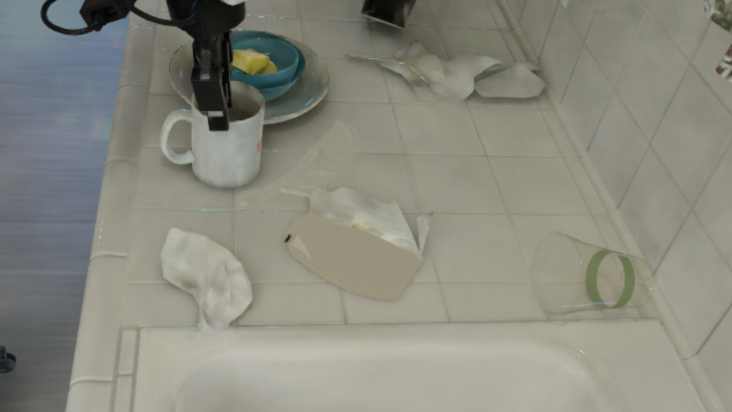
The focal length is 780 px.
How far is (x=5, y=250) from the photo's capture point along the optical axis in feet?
6.50

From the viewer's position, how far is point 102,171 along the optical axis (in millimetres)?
2248

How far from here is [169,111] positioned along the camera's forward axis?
3.355ft

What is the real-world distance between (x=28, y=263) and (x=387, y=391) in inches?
56.00

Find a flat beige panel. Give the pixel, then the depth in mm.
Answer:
(324, 243), 886 mm

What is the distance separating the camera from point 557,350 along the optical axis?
2.743 ft

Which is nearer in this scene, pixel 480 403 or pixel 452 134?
pixel 480 403

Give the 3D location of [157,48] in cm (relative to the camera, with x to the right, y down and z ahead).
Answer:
(-30.3, -22.9, 112.8)

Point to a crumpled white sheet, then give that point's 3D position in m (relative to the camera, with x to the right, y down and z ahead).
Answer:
(530, 83), at (0.245, -0.182, 1.175)

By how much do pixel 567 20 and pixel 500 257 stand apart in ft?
1.38

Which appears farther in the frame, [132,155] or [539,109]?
[539,109]

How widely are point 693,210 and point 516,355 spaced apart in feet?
0.80

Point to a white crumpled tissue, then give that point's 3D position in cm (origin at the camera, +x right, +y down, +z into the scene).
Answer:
(193, 260), at (-17.8, 5.7, 80.8)

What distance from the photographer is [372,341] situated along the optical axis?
0.80 m

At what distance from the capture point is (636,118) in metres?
0.96

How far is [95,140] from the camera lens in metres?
2.34

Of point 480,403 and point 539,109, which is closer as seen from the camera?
point 480,403

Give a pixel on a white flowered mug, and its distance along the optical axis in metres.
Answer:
[242, 142], 0.890 metres

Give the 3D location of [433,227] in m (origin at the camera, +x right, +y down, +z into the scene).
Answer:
(0.080, 0.025, 0.936)

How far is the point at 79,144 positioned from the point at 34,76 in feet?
1.27

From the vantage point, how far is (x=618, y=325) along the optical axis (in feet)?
2.83

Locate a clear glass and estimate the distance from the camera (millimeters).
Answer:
(564, 266), 889 millimeters
